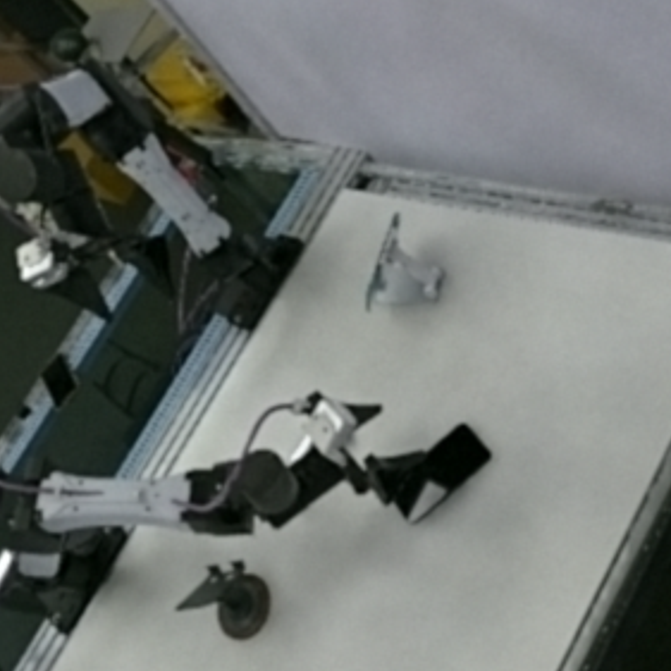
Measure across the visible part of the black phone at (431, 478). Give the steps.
Physical span ~ 14.8 cm
Endpoints: (397, 508), (479, 438)
Span in pixels = sqrt((479 - 397)**2 + (508 - 438)**2) = 108 px
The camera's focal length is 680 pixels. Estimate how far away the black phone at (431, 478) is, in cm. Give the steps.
Depth = focal length * physical span / span in pixels = 680 * 14.8 / 108 = 93.2 cm
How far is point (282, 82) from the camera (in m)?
1.23
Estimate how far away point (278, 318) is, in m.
1.22
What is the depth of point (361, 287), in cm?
114.8
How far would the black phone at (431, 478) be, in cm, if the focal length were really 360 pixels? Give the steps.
Depth = focal length * physical span / span in pixels = 360 * 14.8 / 108 = 49.3 cm
